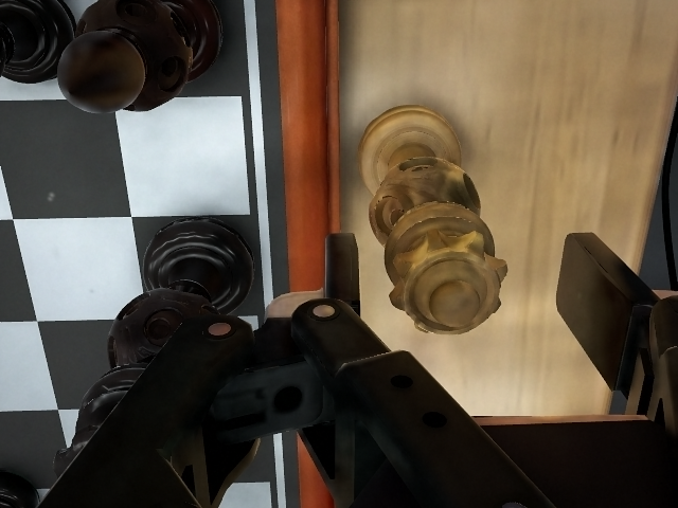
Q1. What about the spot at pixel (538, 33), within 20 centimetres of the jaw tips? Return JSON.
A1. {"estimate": true}

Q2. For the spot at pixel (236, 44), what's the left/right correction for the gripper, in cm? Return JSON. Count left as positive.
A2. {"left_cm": 5.9}

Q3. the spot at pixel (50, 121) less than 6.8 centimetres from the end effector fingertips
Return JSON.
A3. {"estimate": false}

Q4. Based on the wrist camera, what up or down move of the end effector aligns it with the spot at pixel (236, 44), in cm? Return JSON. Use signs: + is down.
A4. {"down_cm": -4.6}

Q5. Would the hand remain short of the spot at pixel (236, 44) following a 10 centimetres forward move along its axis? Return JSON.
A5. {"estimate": false}

